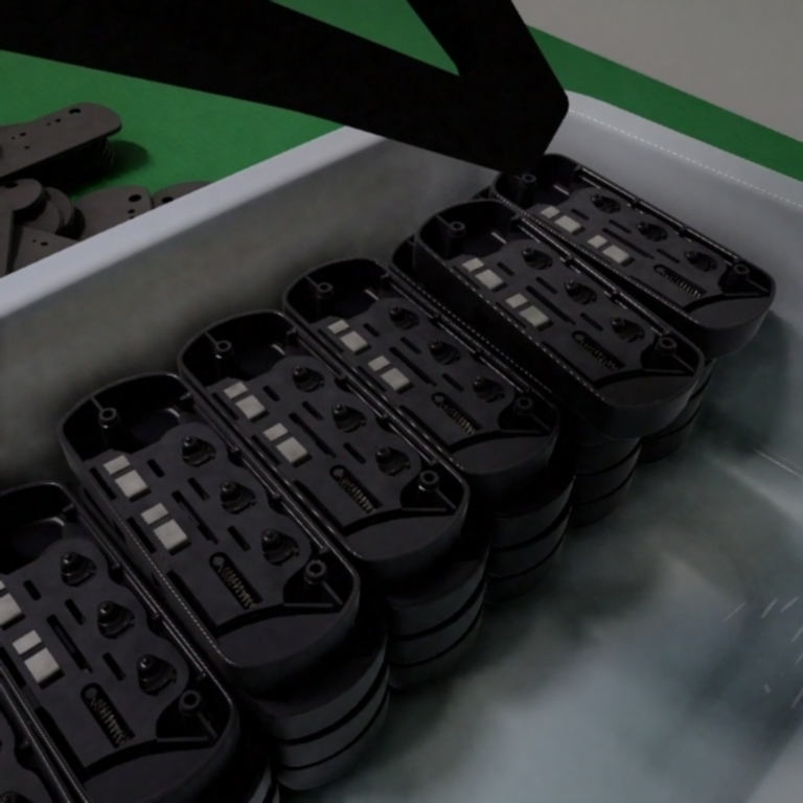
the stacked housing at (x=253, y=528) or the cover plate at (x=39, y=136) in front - the stacked housing
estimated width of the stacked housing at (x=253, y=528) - 33 mm
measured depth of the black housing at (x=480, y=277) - 236 mm
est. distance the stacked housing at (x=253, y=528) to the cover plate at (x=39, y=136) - 261 mm
